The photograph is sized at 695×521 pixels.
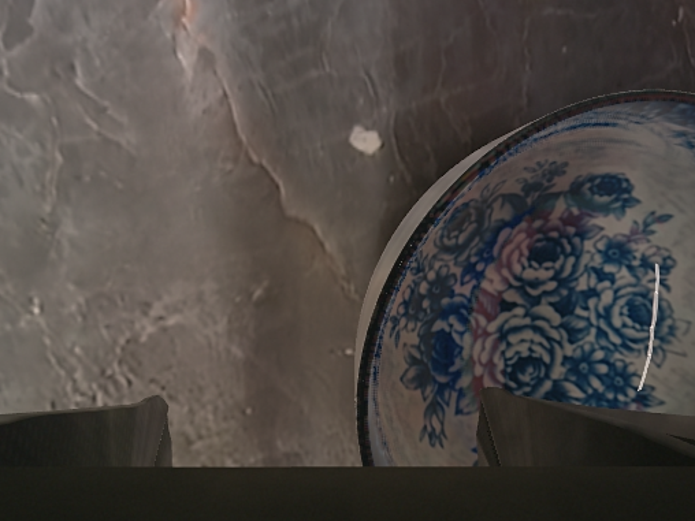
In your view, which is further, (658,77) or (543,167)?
(658,77)

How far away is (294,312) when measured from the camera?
0.730 ft

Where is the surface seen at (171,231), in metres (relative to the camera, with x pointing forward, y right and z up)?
(0.209, -0.042, 0.007)

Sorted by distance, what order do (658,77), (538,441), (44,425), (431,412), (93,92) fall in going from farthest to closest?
(658,77) → (431,412) → (93,92) → (538,441) → (44,425)

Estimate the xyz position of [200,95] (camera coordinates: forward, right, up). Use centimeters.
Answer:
(20.4, -3.5, 3.9)

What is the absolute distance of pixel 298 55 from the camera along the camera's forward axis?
209 millimetres

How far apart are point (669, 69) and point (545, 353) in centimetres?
8.5

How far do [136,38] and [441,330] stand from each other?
102 mm

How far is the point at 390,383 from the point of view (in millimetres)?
207

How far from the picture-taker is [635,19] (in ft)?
0.764

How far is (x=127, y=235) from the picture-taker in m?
0.206

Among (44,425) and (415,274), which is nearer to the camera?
(44,425)

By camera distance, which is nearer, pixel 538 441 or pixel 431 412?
pixel 538 441

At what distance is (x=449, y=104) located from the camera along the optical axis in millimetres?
223

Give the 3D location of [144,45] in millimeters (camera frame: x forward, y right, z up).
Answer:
(198, -47, 49)

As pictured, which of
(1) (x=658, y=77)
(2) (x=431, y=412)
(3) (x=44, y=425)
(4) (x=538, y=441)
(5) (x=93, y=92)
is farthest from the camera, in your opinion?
(1) (x=658, y=77)

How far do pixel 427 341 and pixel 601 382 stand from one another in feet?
0.169

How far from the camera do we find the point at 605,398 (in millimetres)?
234

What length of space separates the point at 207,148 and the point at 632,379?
12.6 centimetres

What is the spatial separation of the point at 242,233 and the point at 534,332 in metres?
0.081

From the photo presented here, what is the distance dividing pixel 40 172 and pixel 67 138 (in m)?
0.010

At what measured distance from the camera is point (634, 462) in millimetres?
69

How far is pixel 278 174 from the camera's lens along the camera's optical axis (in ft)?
0.700
